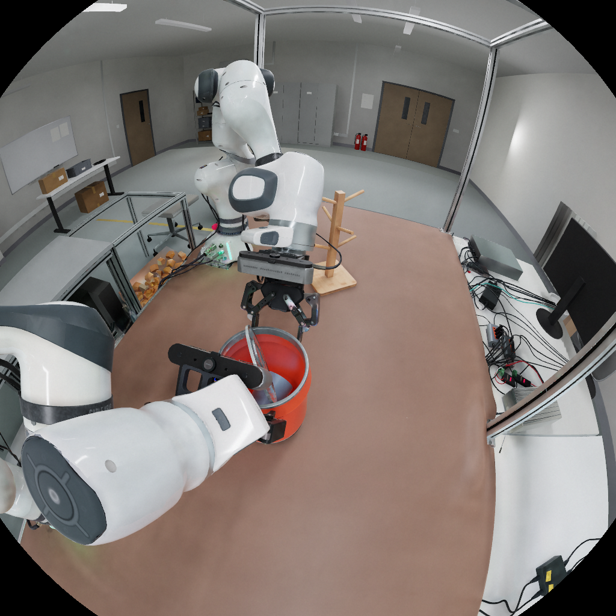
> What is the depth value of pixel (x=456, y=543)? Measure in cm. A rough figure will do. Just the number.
35
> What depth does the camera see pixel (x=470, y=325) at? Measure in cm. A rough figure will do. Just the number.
83
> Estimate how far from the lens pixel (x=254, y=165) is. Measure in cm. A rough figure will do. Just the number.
78
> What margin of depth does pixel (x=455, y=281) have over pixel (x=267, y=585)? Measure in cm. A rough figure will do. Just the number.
70
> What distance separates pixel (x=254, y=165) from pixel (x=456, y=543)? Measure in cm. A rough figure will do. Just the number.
125
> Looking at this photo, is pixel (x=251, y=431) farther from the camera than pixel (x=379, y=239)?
no
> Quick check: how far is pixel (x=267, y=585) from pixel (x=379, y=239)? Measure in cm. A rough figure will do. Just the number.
133
